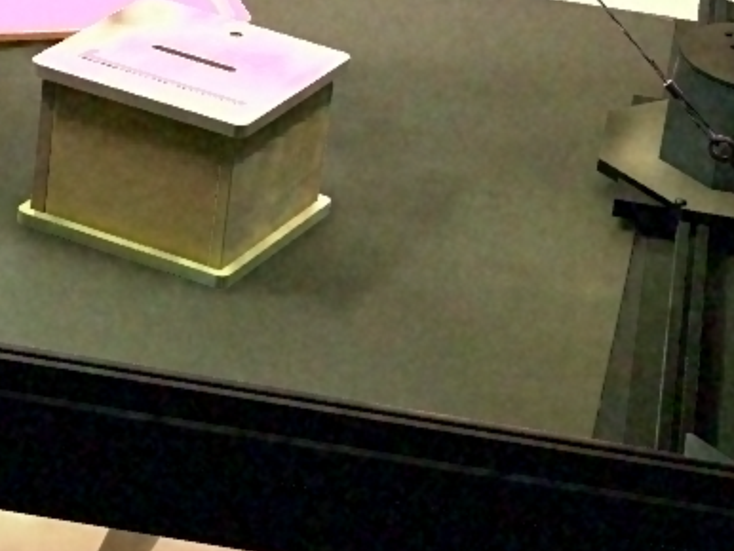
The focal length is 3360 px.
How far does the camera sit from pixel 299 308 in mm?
2028

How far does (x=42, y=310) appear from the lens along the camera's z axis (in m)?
1.986

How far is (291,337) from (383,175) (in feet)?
0.836

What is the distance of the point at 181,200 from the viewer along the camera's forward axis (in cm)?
203.6

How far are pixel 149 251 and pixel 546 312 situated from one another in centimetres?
24.7

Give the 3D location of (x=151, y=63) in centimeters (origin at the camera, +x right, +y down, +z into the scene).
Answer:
(-13.3, -13.0, 206.0)

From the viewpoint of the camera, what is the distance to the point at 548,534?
191.3 cm

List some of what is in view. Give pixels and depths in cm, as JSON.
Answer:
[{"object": "wooden box", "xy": [191, 166], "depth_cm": 202.4}]

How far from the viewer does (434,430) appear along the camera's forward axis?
187.2 centimetres

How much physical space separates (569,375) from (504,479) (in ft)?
0.454

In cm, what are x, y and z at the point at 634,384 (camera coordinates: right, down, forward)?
(15.9, 6.5, 199.3)

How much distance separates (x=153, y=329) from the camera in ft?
6.499

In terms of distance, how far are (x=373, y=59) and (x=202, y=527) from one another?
55.9 centimetres

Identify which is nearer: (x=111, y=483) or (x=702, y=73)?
(x=111, y=483)

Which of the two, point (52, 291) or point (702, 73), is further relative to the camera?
point (702, 73)

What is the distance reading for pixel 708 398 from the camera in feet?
6.524

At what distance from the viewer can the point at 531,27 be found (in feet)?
8.184
